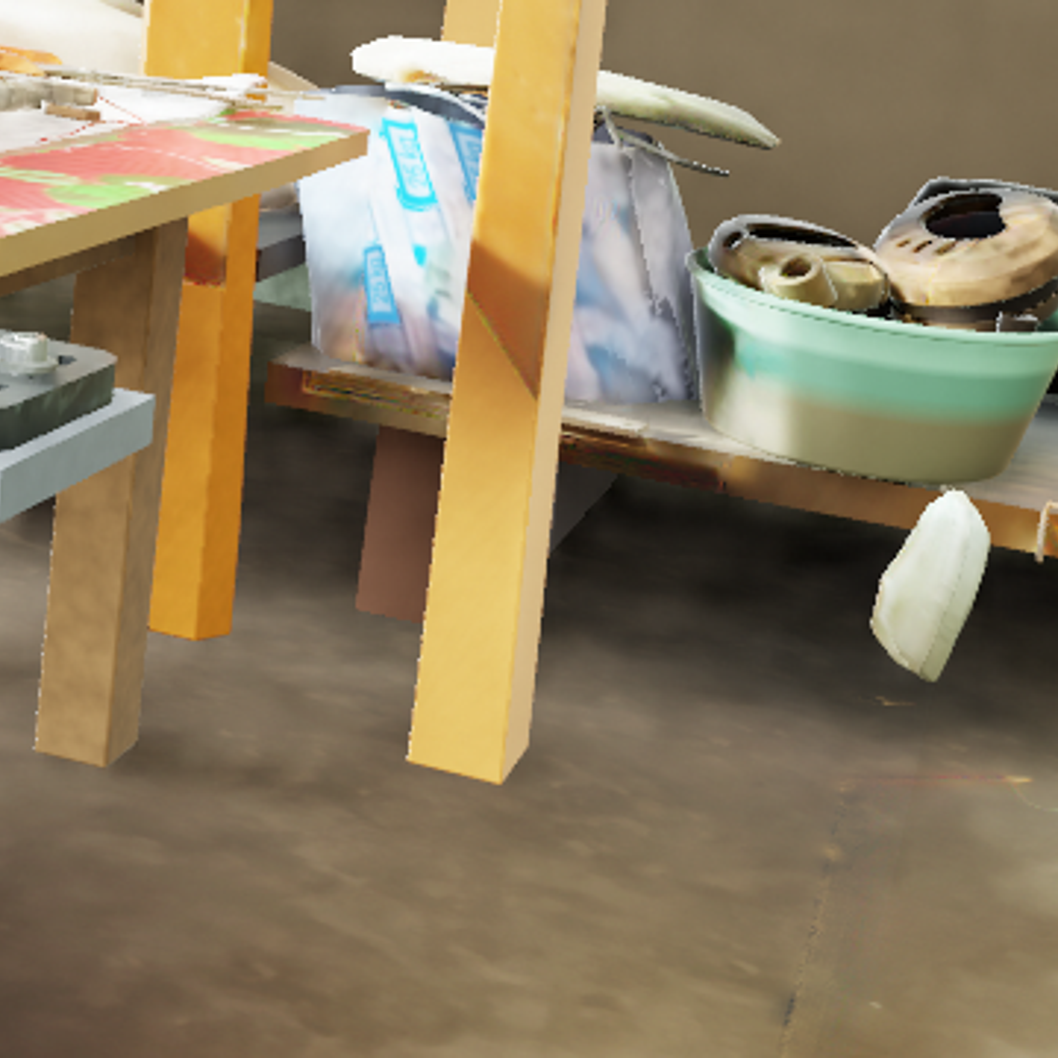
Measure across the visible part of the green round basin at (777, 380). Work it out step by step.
True size ≈ 19.6 cm
Edges: (696, 348), (1040, 404)
Size in pixels = √((1040 − 696)² + (404 − 348)²) = 349 px
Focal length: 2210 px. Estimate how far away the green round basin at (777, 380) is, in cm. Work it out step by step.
Depth = focal length × true size ÷ size in pixels = 2210 × 19.6 ÷ 349 = 124.1 cm
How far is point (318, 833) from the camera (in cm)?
107.4
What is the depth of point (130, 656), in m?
1.110
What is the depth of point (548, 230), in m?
1.061
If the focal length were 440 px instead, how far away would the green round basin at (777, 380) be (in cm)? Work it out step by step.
Depth = focal length × true size ÷ size in pixels = 440 × 19.6 ÷ 349 = 24.7 cm
